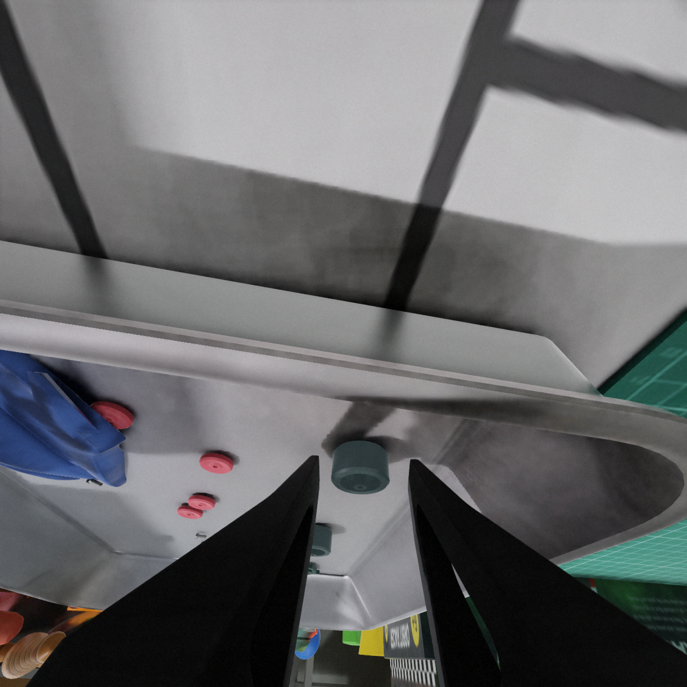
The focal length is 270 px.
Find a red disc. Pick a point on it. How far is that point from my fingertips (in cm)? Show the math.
Where the fingertips would meet: pixel (363, 471), depth ~ 10.5 cm
Red disc: pixel (126, 419), depth ~ 9.5 cm
Forward = object depth - fingertip depth = 9.5 - 10.5 = -1.0 cm
Right of the fingertips ~ -8.3 cm
Down from the fingertips ~ -2.2 cm
Straight-line distance = sqrt(forward**2 + right**2 + down**2) = sqrt((-1.0)**2 + (-8.3)**2 + (-2.2)**2) = 8.6 cm
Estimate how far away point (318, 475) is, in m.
0.10
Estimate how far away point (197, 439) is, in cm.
10.8
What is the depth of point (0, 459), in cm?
9.3
